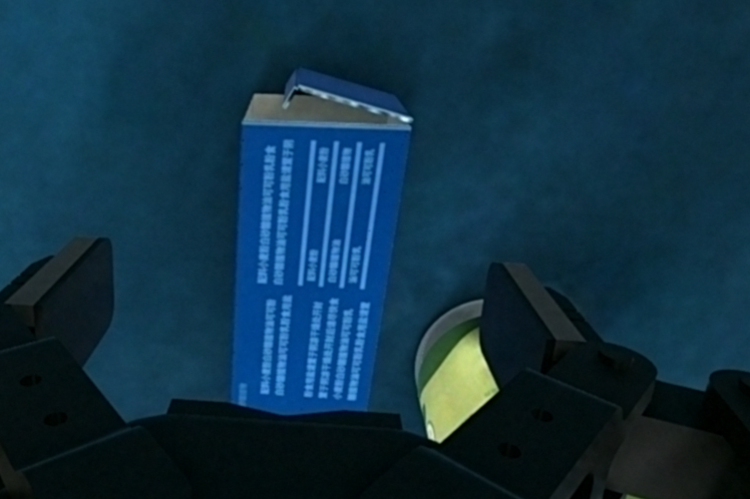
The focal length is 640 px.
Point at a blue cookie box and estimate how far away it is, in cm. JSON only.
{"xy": [302, 232], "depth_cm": 20.4}
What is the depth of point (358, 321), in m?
0.215
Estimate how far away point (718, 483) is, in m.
0.092
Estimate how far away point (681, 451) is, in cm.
9.3
